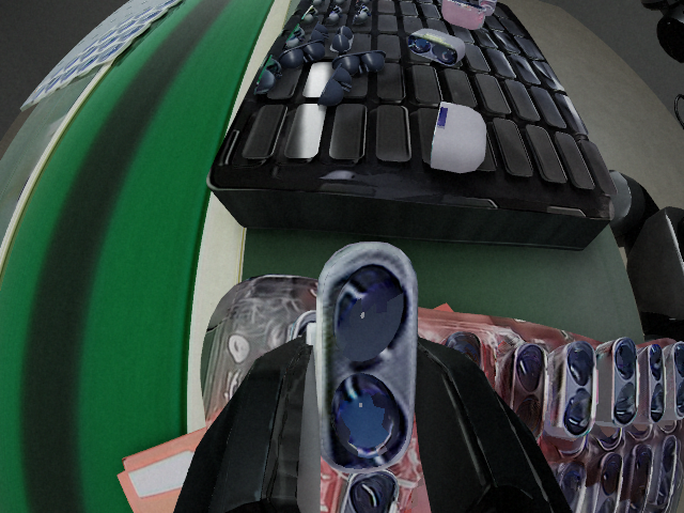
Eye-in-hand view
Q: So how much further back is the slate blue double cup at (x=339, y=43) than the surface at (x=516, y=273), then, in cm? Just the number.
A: 3.8
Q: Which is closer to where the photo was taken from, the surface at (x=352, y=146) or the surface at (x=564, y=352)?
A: surface at (x=564, y=352)
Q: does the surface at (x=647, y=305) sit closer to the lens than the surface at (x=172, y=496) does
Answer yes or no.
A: no
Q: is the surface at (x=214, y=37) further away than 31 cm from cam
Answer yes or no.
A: yes
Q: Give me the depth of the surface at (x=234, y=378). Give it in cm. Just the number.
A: 14.5
